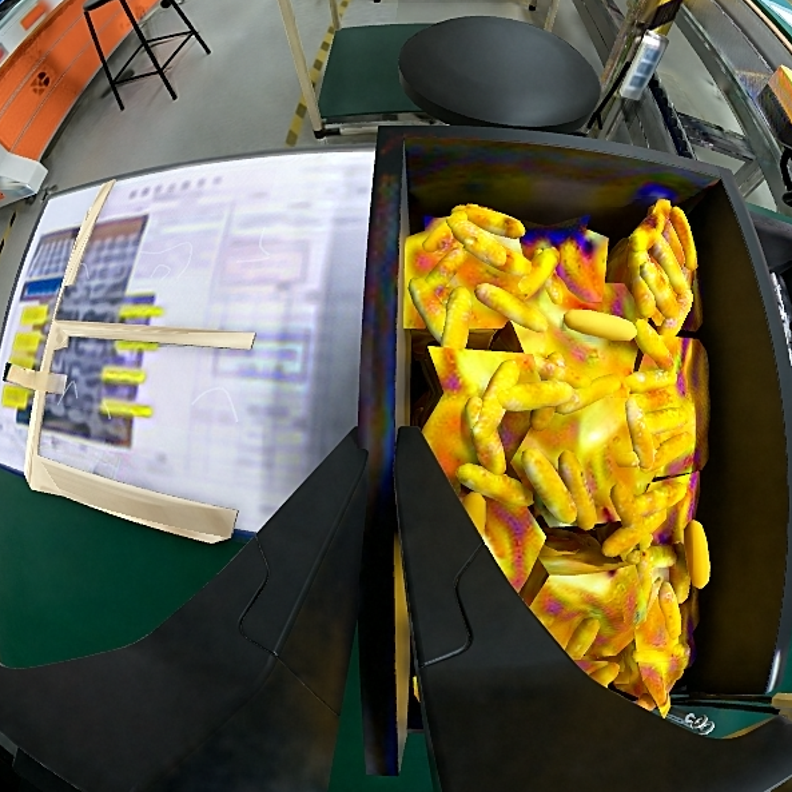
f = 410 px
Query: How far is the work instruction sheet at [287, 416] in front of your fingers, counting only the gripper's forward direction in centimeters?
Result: About 7.7 cm.
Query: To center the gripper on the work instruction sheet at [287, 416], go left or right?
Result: Left.
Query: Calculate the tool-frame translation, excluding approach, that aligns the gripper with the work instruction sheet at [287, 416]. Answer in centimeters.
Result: Left by 5.5 cm, down by 5.4 cm.
